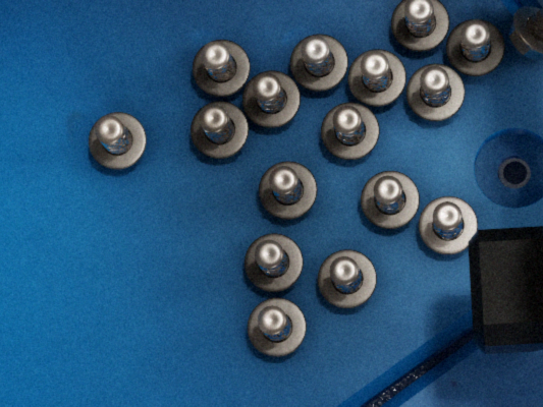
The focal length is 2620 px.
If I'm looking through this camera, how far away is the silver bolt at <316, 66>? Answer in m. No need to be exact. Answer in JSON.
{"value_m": 1.5}
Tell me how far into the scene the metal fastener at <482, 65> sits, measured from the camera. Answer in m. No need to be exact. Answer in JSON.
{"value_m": 1.5}
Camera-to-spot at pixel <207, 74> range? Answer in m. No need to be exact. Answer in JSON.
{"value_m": 1.5}
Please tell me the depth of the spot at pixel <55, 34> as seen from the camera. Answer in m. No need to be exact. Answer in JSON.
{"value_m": 1.5}
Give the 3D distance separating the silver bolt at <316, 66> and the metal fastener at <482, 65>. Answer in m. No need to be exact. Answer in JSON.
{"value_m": 0.1}
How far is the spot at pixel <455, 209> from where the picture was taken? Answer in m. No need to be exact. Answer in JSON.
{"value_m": 1.4}
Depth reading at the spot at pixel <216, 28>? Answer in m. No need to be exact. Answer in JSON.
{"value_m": 1.5}
